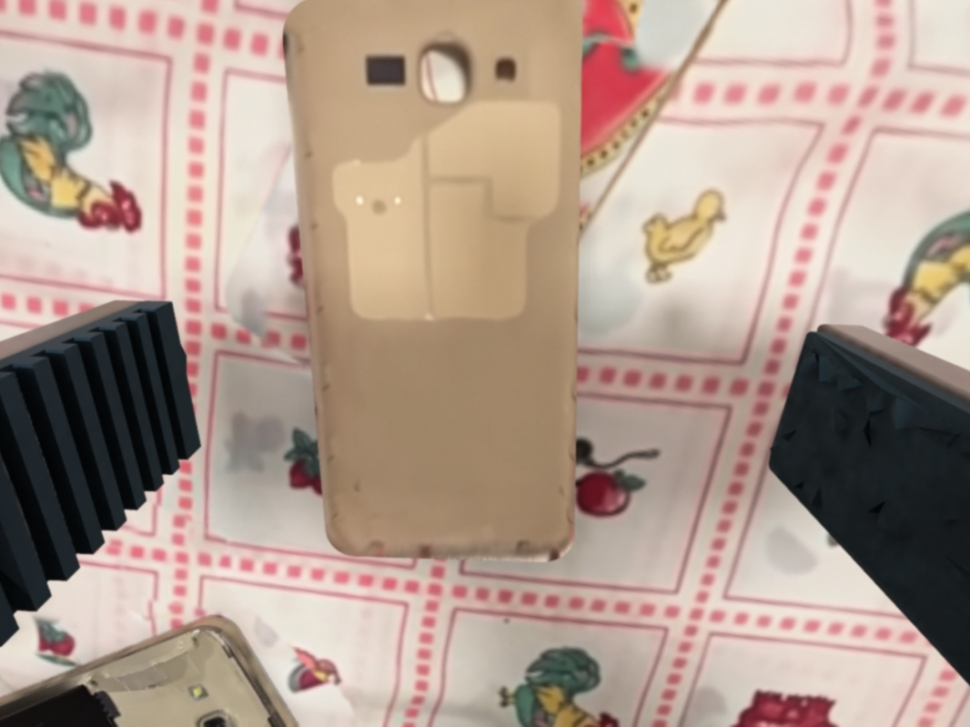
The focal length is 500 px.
Question: Quick one: is the surface at (380, 510) leftward of the tool tip? Return a boolean.
Answer: true

Question: 10 cm forward along the gripper axis — would that still leave it short of the gold phone back cover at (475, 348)? Return a boolean.
Answer: false

Question: How far forward, along the gripper's axis, is the surface at (380, 510) from the tips of the jaws in centimetres? Just the number.
Answer: 6.0

Question: How much approach distance remains between the fingertips and the surface at (543, 85) in centimetres? Just the number.
Answer: 8.1

Question: What is the remaining forward travel for the fingers to reach the surface at (485, 508) in centimetres? Just the number.
Answer: 6.0

Question: Relative to my gripper, is the surface at (543, 85) on the left or the right?
Answer: right

Question: Which way, and how far, should the hand shift sideways to be centered on the surface at (485, 508) in centimetres? Just the number. Use signs: + is right.
Answer: 0.3

